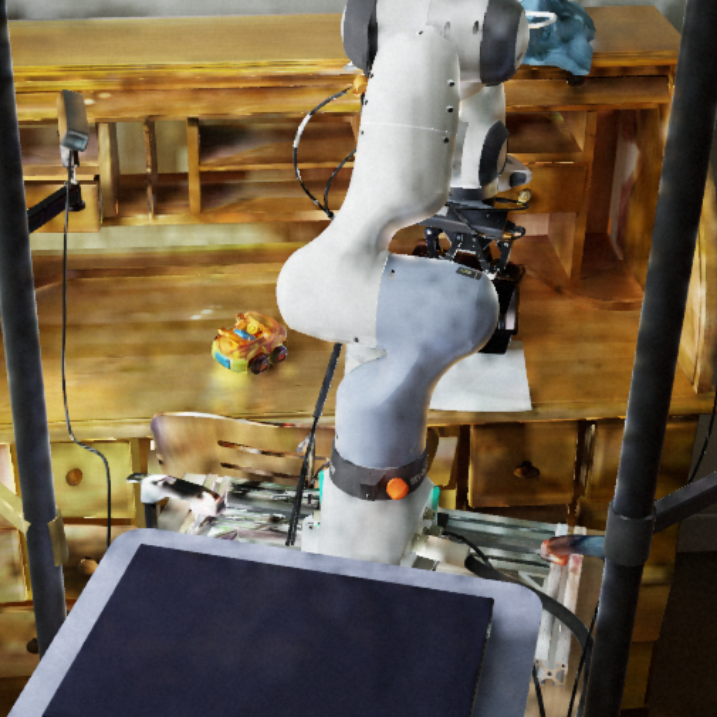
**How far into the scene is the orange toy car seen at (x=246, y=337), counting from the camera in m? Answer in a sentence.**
The camera's distance to the orange toy car seen at (x=246, y=337) comes out to 2.25 meters.

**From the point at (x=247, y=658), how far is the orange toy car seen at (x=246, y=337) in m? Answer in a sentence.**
The Euclidean distance from the point at (x=247, y=658) to the orange toy car seen at (x=246, y=337) measures 0.98 meters.

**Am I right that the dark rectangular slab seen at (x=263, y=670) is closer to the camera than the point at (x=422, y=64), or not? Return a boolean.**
true

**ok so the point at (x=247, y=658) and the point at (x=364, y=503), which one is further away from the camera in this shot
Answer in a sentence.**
Of the point at (x=247, y=658) and the point at (x=364, y=503), the more distant from the viewpoint is the point at (x=364, y=503).

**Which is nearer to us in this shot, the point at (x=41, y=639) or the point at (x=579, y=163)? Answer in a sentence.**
The nearer to the camera, of the point at (x=41, y=639) and the point at (x=579, y=163), is the point at (x=41, y=639).

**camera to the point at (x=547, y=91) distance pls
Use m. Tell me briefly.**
The depth of the point at (x=547, y=91) is 2.29 meters.

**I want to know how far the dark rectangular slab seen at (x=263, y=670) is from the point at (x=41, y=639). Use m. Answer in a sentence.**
distance from the dark rectangular slab seen at (x=263, y=670) to the point at (x=41, y=639) is roughly 0.40 meters

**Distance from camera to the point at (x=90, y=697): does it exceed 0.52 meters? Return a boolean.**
true

